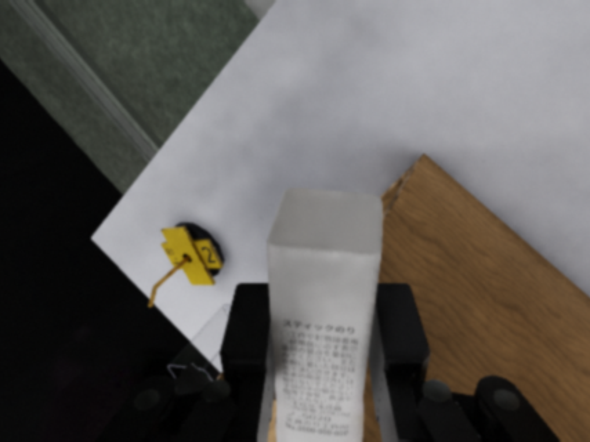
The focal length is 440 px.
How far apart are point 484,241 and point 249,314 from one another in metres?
0.242

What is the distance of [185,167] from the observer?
17.30 inches

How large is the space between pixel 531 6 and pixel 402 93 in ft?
0.291

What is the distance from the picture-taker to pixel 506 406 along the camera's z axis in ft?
0.209

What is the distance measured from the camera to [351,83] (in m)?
0.311

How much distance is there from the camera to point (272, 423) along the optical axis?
165 mm

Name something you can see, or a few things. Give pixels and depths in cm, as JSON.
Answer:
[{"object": "white box", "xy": [332, 242], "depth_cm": 7.0}, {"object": "yellow ticket", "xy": [201, 276], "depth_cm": 49.3}]

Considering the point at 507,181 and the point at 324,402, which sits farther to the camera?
the point at 507,181

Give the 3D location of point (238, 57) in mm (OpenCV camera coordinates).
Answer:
(-44, -129, 344)

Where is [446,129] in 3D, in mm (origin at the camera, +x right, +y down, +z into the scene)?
(105, -63, 295)

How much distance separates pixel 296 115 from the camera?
34.7 cm

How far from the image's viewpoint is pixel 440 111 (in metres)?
0.291

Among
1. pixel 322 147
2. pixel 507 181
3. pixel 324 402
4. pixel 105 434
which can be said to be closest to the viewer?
pixel 105 434

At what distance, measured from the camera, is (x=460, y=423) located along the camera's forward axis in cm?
6.3

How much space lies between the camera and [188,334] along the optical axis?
619mm

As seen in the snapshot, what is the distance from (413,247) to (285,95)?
168mm

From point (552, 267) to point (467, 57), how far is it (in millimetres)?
161

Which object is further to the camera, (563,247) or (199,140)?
(199,140)
